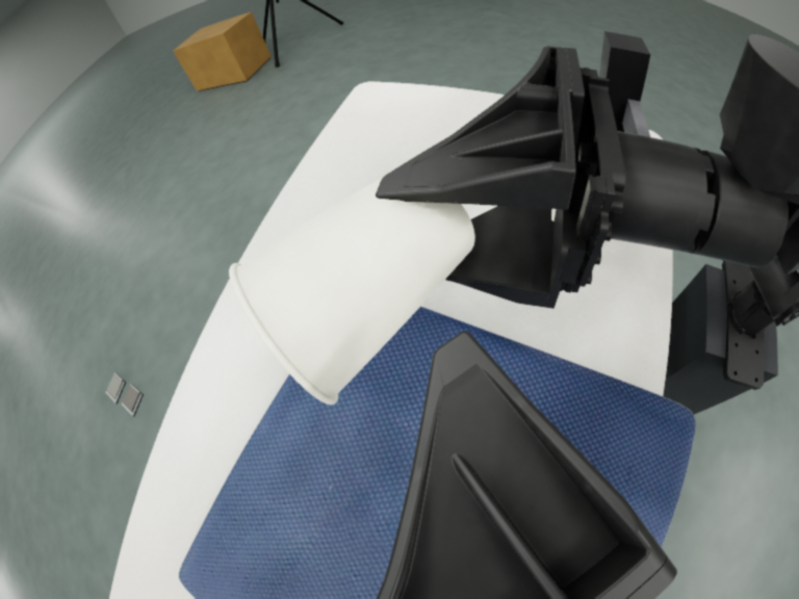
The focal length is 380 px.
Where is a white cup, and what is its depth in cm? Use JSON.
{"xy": [338, 286], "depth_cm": 13.8}
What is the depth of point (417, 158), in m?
0.154
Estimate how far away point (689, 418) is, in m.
0.280
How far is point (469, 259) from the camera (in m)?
0.199
